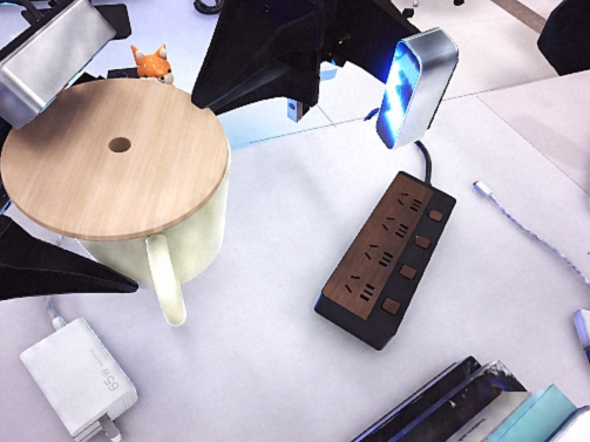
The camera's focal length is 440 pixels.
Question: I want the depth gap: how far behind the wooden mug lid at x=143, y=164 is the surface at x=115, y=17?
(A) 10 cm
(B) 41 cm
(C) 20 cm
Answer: B

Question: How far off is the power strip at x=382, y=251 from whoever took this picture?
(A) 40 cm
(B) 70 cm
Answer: A

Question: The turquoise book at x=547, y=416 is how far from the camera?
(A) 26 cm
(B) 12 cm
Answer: A

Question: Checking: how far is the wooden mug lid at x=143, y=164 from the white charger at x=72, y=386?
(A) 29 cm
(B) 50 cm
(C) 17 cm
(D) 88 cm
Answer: C

